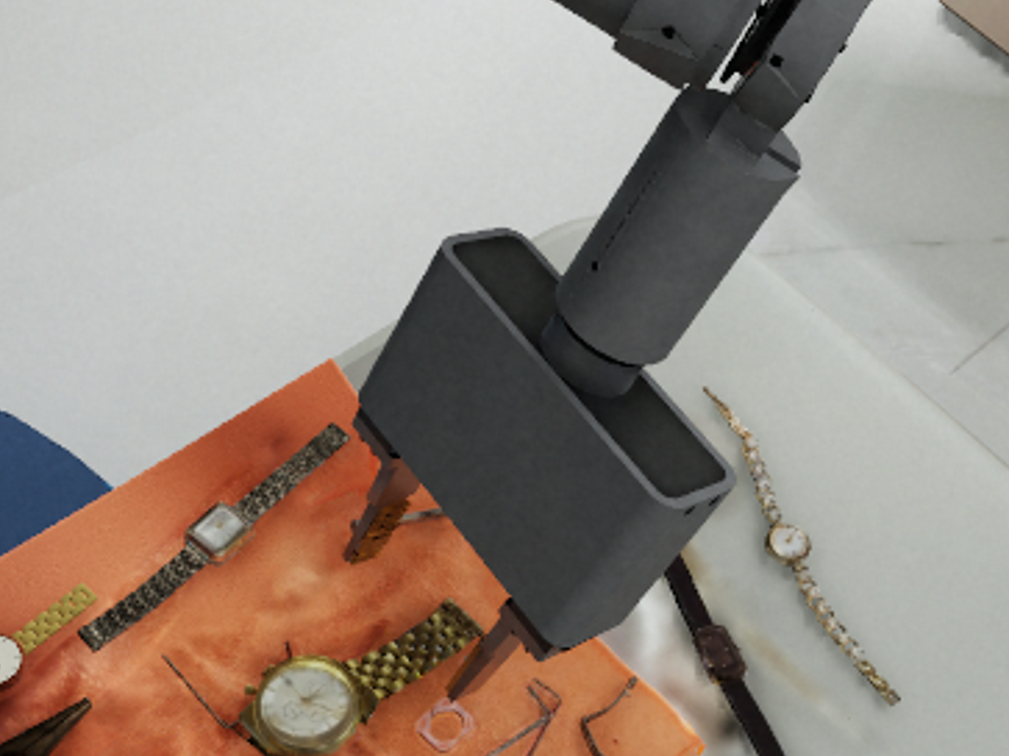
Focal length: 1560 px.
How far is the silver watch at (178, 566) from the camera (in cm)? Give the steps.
True size ≈ 16.5 cm
Endpoints: (85, 641), (345, 433)
Apparent size = √((345 − 85)² + (641 − 433)²) = 333 px
Distance from the camera = focal length × true size ÷ apparent size = 1560 × 16.5 ÷ 333 = 77.3 cm
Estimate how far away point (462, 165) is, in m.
1.970
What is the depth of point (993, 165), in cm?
215.6
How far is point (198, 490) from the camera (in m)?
0.746
